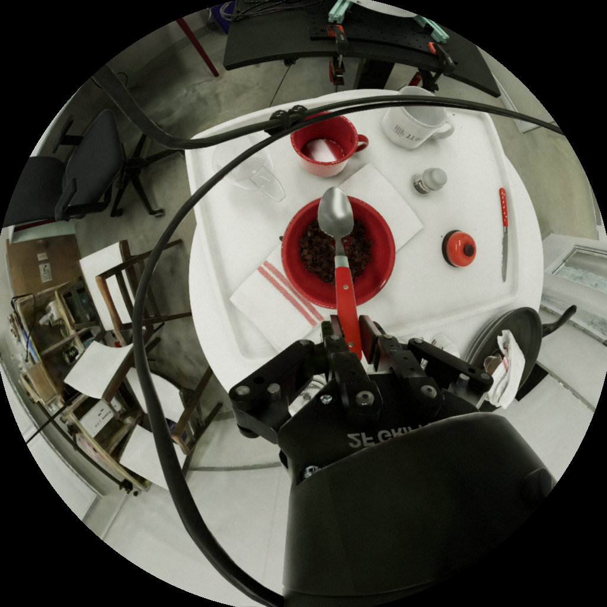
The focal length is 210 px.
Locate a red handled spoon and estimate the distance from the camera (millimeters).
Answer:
[334,221], 225 millimeters

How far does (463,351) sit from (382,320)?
23.9cm

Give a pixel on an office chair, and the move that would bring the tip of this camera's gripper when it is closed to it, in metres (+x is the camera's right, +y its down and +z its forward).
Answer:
(99, 173), offset (-0.958, -0.609, 0.352)

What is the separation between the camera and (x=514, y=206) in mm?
261

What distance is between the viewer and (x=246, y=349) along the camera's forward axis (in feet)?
1.31

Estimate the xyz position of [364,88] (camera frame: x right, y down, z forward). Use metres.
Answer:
(0.161, -0.565, 0.341)

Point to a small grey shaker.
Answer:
(431,176)

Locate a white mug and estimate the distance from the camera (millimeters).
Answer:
(403,124), 214 millimeters

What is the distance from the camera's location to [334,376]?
0.10 meters

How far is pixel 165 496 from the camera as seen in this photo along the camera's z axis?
0.69m

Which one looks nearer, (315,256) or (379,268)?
(379,268)

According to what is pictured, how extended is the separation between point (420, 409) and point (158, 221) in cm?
145.4

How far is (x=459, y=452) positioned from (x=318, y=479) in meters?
0.03

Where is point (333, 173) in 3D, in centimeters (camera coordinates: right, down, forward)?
(4.7, -20.4, 29.1)

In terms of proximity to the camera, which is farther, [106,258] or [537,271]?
[106,258]

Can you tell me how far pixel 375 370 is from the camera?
4.89 inches

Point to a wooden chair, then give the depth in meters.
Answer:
(101, 361), 0.671 meters

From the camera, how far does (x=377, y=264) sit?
0.32 meters

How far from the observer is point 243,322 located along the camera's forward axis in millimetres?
391

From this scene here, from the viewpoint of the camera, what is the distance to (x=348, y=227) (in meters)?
0.22

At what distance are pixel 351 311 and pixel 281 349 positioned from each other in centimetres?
24.6
